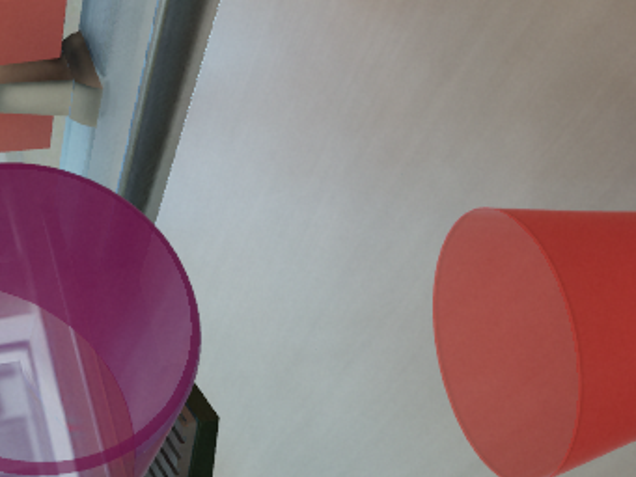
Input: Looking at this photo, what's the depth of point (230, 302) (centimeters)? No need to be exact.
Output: 84 cm
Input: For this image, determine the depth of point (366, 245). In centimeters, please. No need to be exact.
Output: 59 cm
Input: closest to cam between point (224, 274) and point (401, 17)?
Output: point (401, 17)
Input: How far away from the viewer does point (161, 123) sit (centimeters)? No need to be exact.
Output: 93 cm
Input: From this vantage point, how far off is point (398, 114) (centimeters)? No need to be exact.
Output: 54 cm
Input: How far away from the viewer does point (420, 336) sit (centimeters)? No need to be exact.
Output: 55 cm
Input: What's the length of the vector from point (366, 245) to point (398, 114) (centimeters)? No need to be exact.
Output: 8 cm
